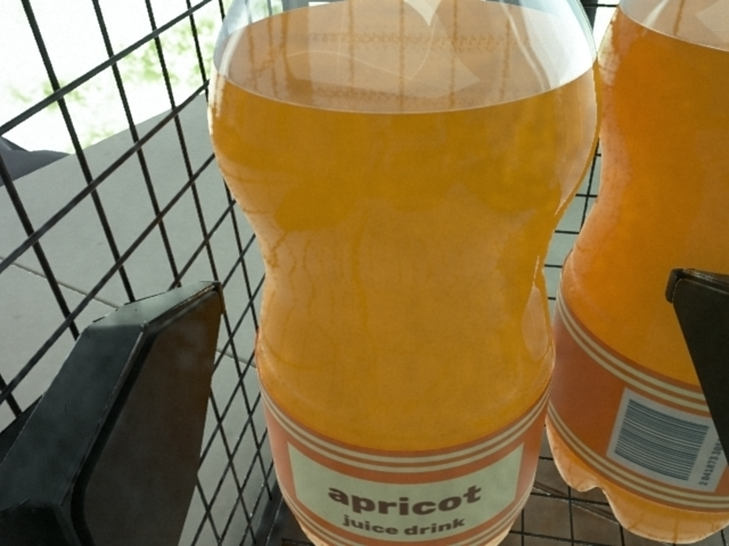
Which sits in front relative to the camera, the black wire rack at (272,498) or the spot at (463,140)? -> The spot at (463,140)
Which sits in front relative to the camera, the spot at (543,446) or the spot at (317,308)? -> The spot at (317,308)
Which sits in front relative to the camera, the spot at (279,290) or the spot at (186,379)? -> The spot at (186,379)
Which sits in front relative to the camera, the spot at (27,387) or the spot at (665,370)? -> The spot at (665,370)
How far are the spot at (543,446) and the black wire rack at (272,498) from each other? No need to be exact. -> 8 centimetres
